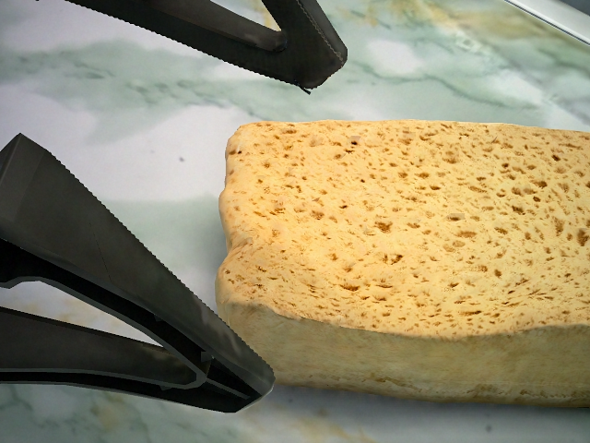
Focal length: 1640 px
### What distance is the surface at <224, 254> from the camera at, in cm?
roughly 45.2 centimetres

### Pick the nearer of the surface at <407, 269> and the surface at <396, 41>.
the surface at <407, 269>

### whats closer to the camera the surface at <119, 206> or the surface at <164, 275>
the surface at <164, 275>

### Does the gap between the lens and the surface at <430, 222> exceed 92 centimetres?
no

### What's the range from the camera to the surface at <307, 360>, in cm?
roughly 41.2 centimetres

